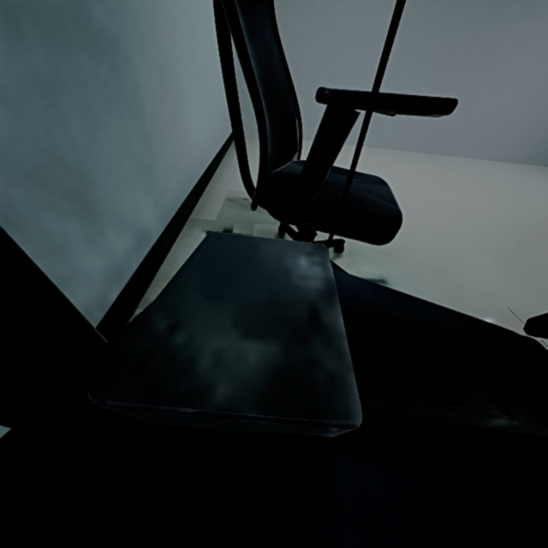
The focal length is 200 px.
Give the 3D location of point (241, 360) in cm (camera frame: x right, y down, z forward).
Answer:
(-1.0, 2.6, 6.2)

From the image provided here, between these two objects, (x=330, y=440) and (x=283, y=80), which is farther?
(x=283, y=80)

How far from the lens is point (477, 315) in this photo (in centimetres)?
94.9

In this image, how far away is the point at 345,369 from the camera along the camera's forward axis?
63 millimetres

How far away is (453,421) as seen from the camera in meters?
0.091

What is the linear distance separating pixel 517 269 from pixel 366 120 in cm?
185.8

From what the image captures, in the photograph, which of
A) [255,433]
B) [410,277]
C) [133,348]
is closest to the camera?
[133,348]

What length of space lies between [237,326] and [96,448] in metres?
0.070

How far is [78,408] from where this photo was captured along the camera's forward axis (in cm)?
8.2

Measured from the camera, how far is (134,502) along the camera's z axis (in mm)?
67

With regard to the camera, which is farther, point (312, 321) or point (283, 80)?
point (283, 80)

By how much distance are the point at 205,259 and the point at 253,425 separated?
6.7cm

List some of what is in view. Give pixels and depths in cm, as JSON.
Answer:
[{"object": "chair", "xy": [265, 68], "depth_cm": 68.3}, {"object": "dark rectangular box", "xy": [254, 354], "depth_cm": 6.4}]

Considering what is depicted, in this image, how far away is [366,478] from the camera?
3.05 inches

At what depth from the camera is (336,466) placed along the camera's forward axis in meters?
0.079

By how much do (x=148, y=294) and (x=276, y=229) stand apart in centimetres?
81.8

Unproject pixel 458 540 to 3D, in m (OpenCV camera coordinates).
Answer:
(0.063, 0.091, 0.069)

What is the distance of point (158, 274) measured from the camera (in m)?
0.947
